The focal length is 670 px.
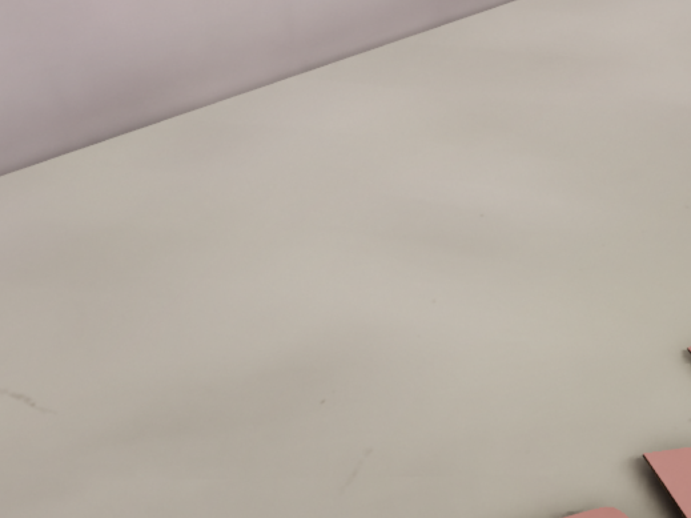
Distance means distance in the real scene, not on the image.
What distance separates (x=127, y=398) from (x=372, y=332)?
10.2cm

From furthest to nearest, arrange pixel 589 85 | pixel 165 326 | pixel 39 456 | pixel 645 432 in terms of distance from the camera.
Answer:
pixel 589 85 → pixel 165 326 → pixel 39 456 → pixel 645 432

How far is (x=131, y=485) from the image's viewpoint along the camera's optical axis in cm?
23.3

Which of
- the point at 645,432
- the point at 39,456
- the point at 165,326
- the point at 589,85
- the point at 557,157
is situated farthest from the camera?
the point at 589,85

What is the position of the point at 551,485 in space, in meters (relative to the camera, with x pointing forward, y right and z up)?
(0.214, 0.064, -0.071)

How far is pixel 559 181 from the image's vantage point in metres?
0.339

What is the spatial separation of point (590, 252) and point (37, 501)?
9.44 inches

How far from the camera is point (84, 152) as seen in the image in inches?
17.25

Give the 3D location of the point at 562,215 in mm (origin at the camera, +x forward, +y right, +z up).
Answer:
(318, 101, 21)

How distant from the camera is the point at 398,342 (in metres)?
0.269

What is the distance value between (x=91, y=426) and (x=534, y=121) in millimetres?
285

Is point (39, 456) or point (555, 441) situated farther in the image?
point (39, 456)

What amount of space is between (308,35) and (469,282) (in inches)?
12.10

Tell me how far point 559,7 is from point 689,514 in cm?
42.4

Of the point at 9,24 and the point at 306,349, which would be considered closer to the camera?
the point at 306,349

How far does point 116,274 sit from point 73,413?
3.37 inches

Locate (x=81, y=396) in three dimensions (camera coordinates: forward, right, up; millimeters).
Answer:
(268, -107, -56)

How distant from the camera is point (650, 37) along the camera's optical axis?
0.453 meters

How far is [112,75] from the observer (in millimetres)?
467

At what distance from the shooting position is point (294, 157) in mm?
394

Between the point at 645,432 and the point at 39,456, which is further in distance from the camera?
the point at 39,456

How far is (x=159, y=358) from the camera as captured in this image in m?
0.279

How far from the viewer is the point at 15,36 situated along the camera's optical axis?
16.76 inches
